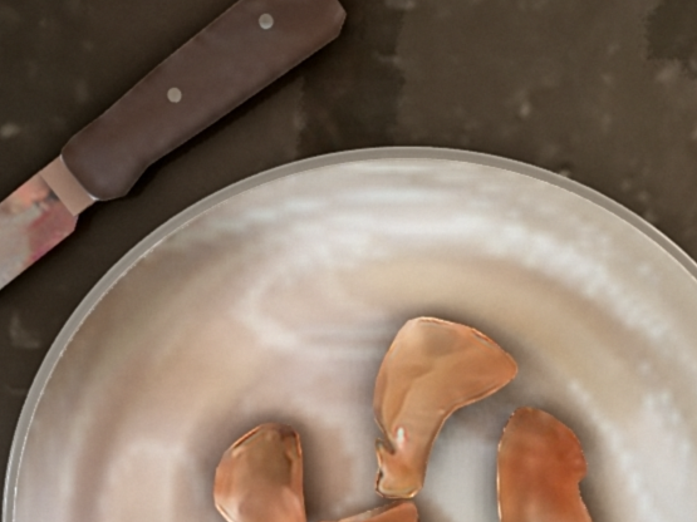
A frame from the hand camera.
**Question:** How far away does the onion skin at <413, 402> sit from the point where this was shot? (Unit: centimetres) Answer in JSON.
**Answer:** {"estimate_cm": 21}

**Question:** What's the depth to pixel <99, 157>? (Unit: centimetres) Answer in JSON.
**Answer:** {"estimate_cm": 22}

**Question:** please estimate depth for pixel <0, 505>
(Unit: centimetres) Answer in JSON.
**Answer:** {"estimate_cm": 24}

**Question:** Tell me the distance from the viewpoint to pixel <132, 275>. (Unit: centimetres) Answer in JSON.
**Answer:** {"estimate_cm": 20}

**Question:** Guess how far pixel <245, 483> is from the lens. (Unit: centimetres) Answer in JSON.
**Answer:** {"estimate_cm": 21}

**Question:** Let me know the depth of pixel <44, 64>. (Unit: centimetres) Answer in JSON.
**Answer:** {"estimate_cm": 23}

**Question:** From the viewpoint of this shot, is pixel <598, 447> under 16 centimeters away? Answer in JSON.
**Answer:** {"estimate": false}

